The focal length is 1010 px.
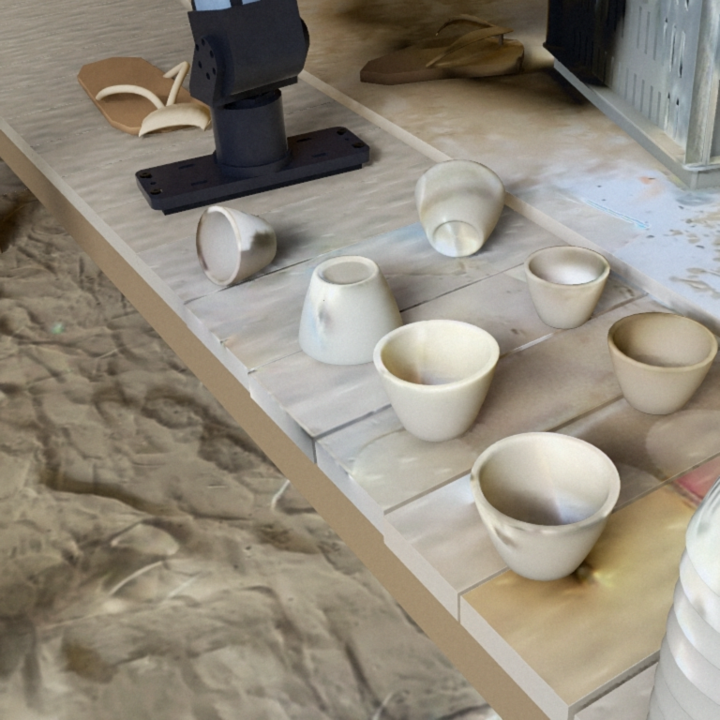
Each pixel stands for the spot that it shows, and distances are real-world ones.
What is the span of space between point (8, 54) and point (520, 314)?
864mm

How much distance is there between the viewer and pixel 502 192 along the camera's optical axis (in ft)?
2.451

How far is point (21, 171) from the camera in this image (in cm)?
113.5

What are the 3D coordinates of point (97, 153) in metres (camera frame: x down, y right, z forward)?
(-0.198, -0.252, 0.965)

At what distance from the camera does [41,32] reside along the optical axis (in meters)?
1.326

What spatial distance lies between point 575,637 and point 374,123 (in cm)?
63.8

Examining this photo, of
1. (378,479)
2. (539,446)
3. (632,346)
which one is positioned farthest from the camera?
(632,346)

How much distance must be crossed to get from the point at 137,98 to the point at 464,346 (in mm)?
621

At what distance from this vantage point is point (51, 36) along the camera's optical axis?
1.309 metres

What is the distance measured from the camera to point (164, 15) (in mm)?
1356

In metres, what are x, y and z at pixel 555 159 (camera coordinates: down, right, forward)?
(-0.169, 0.165, 0.852)

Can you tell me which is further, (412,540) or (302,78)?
(302,78)

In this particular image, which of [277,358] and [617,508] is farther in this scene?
[277,358]

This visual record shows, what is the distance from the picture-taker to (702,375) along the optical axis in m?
0.557

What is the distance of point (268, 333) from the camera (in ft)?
2.229

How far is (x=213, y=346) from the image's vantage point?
2.271 ft

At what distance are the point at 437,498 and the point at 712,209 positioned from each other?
368 millimetres

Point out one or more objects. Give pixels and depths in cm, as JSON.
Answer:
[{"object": "brown sandal", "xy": [435, 55], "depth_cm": 105.8}, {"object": "clay cup", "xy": [238, 248], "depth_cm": 70.8}]
